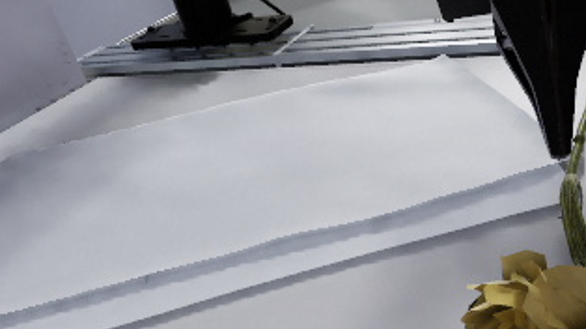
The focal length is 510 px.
What's the range from the camera to the white wrapping paper at 223,217?
a: 0.348 meters
b: 0.887 meters
c: 0.218 meters
d: 0.556 meters

a

Is the camera more than 0.52 meters away from the surface at 331,199?
a: Yes
b: No

b

Please report the distance between the lens and the surface at 174,230.
a: 0.731 meters
b: 0.350 meters

b

Checking: how far is the surface at 446,236 from the white wrapping paper at 223,217?
a: 0.146 meters
b: 0.271 meters

a

